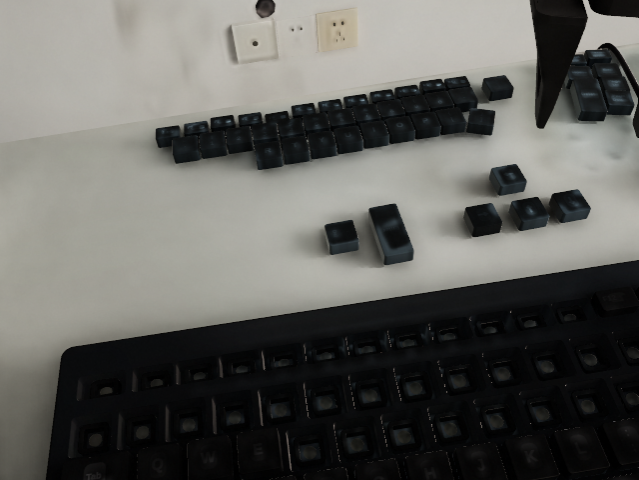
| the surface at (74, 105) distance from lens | 124.7 cm |
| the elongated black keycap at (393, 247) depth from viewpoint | 30.5 cm |
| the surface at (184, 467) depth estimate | 22.8 cm |
